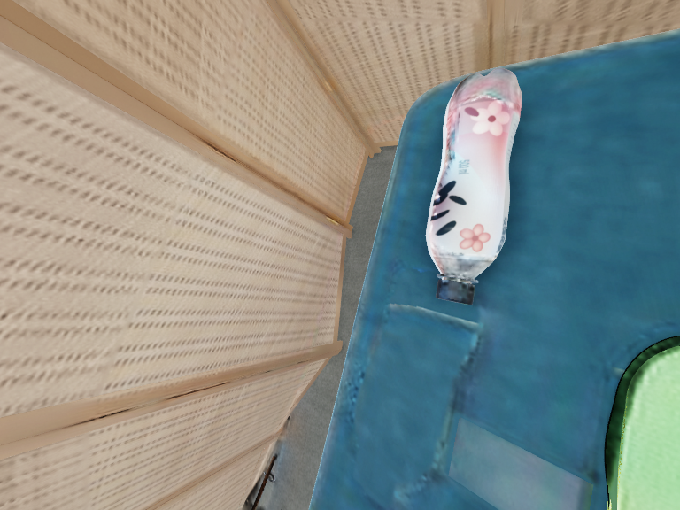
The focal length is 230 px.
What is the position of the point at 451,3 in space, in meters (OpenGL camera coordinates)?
(0.252, 0.569, -0.528)

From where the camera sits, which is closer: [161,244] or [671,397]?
[671,397]

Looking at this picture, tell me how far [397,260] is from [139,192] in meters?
0.505

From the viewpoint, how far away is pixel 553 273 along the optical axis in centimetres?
19.7

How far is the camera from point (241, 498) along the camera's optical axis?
42.25 inches

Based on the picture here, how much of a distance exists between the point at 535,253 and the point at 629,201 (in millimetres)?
73

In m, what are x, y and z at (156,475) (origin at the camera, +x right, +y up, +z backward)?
(-0.478, -0.573, -0.606)

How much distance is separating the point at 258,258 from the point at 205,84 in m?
0.434

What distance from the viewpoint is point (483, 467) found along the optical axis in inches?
7.57

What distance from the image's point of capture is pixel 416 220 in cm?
26.7

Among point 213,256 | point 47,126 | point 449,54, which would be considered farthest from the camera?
point 449,54

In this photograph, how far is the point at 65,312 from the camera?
0.365m

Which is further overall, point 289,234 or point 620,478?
point 289,234

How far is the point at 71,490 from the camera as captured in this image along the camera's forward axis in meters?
0.441

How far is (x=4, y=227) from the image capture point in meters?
0.321

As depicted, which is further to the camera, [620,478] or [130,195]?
[130,195]

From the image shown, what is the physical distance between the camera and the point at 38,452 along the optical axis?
35.5cm

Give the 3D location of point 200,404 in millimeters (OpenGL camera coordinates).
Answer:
(-341, -364, -569)

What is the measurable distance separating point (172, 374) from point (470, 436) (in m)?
0.553

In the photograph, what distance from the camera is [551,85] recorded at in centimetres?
22.8

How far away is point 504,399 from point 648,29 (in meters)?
0.827

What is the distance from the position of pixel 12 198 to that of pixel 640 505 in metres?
0.716

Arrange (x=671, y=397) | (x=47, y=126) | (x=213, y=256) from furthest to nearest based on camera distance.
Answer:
1. (x=213, y=256)
2. (x=47, y=126)
3. (x=671, y=397)
